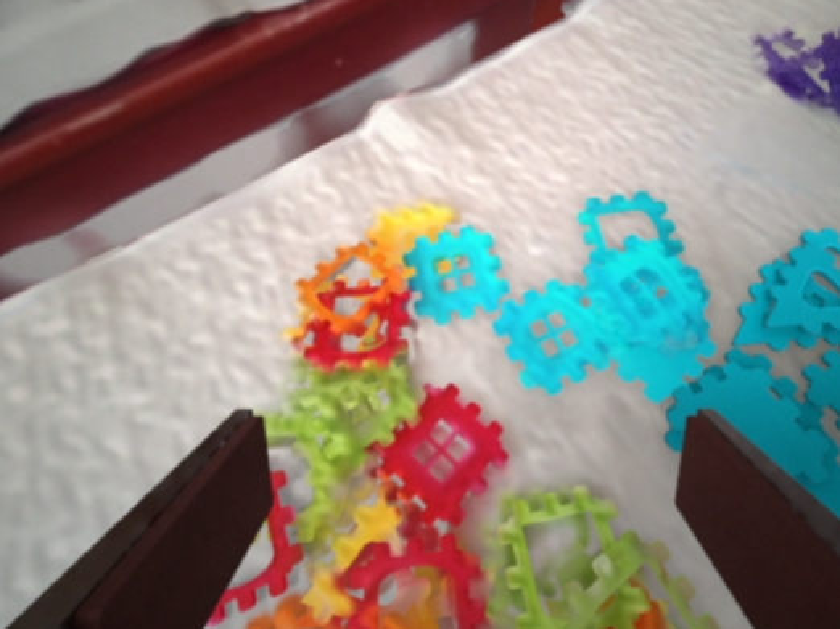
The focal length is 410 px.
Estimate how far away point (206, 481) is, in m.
0.07
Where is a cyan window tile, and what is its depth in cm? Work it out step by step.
Position in the image: (428, 277)
Edges: (409, 286), (501, 263)
Apparent size = √((501 − 409)² + (286 − 263)²) = 95 px
Real size ≈ 5.5 cm
Depth = focal length × real size / apparent size = 410 × 5.5 / 95 = 23.7 cm
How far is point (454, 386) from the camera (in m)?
0.21
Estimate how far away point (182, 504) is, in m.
0.07
